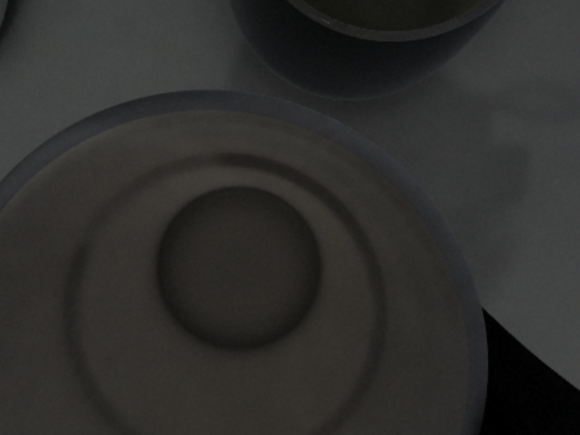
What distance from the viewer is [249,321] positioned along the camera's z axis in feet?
0.491

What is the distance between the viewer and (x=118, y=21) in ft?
0.697

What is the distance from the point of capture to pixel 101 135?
0.068 metres

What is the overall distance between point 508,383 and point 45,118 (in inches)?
7.90

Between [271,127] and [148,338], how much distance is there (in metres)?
0.077

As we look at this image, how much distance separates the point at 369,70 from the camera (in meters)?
0.153

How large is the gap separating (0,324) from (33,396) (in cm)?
1.4

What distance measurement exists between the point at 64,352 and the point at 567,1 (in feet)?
0.741

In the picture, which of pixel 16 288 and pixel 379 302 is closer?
pixel 16 288

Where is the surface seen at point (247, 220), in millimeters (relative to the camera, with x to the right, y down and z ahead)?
(-12, 1, 147)

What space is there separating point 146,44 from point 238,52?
0.038 metres

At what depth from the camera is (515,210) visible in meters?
0.227

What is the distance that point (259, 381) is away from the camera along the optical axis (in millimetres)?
131

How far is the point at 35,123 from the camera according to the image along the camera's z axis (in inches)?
8.47

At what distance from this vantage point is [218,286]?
149 millimetres

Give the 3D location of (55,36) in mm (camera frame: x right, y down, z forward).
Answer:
(-96, -74, 212)

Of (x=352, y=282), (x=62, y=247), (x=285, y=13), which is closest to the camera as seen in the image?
(x=62, y=247)

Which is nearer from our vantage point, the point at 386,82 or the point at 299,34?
the point at 299,34

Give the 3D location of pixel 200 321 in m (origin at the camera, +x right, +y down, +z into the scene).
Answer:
(-0.025, 0.029, 0.149)

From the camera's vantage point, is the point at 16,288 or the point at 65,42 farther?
the point at 65,42

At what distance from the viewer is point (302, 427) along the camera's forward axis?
0.347 ft

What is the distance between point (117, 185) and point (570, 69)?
0.201 metres

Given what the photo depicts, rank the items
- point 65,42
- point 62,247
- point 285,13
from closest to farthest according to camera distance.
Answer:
point 62,247
point 285,13
point 65,42
